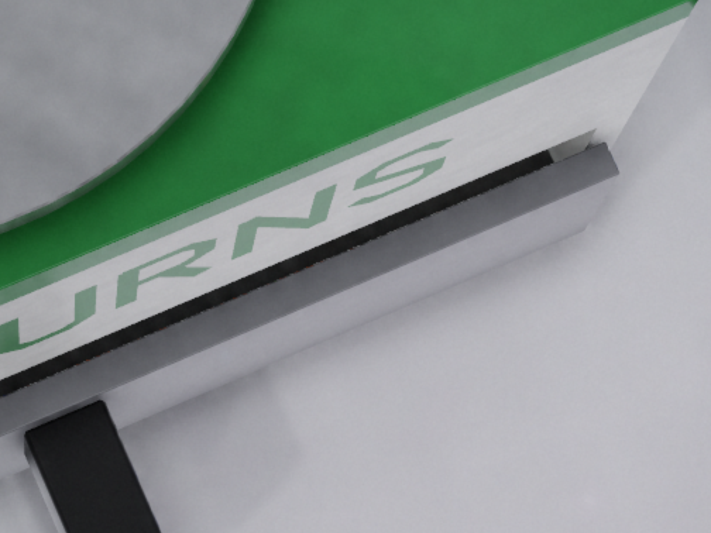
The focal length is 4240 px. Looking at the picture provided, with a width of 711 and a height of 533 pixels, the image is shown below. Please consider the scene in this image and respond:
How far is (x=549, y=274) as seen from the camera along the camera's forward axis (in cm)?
62.1

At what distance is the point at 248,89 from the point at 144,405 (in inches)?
3.99

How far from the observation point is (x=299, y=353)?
24.25 inches

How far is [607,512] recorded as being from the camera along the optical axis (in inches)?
24.20

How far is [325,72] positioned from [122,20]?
26mm

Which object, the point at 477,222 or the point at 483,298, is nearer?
the point at 477,222

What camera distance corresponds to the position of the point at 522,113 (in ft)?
1.759

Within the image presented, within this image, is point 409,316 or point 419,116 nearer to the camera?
point 419,116

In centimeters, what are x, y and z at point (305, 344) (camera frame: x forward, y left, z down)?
(60.7, 0.7, 1.1)

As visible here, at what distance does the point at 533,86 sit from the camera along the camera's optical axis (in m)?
0.522

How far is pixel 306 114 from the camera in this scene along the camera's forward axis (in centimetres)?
50.5

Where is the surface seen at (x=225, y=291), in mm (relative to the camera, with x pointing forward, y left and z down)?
(595, 18, 3)

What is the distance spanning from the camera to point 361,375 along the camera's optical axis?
616mm

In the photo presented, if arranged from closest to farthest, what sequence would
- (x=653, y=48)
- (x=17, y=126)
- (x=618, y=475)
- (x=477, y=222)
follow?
1. (x=17, y=126)
2. (x=653, y=48)
3. (x=477, y=222)
4. (x=618, y=475)

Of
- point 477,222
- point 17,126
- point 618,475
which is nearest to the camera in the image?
point 17,126

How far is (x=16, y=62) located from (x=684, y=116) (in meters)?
0.157

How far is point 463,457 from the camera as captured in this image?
0.615 meters

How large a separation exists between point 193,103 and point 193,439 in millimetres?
117

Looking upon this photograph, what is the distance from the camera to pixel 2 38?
1.635ft

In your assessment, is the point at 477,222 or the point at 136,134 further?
the point at 477,222

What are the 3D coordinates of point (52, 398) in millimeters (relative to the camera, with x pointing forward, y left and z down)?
(569, 41, 18)

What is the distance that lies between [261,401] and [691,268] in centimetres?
6.6

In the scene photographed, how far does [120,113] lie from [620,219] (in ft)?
0.468
